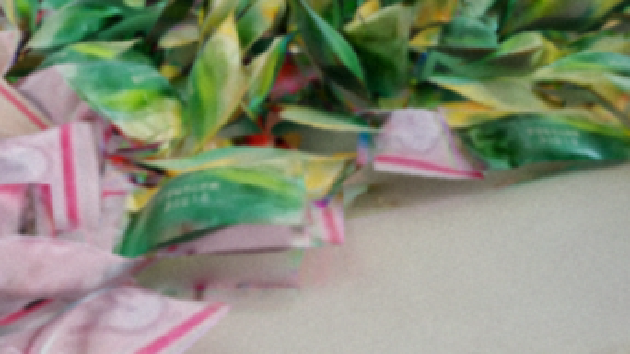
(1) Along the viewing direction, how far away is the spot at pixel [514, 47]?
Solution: 28.0 centimeters.
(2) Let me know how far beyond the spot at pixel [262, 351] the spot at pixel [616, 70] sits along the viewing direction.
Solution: 8.9 centimeters.
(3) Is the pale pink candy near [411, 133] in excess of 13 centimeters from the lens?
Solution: Yes.
